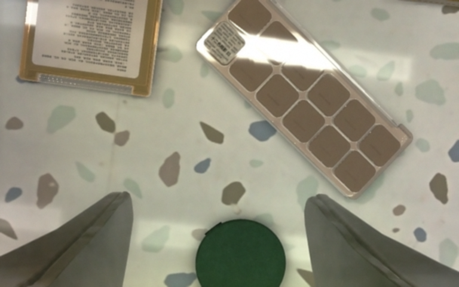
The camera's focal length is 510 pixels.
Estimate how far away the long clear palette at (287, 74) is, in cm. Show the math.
Physical span ≈ 12.9 cm
Edge pixels: (223, 12), (385, 169)
Span in pixels = √((385 − 223)² + (169 − 12)²) = 226 px
Distance from the camera = focal length × physical span ÷ span in pixels = 510 × 12.9 ÷ 226 = 29.1 cm
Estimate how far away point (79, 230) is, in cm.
10.9
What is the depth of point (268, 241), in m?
0.298
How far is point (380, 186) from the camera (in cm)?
30.8
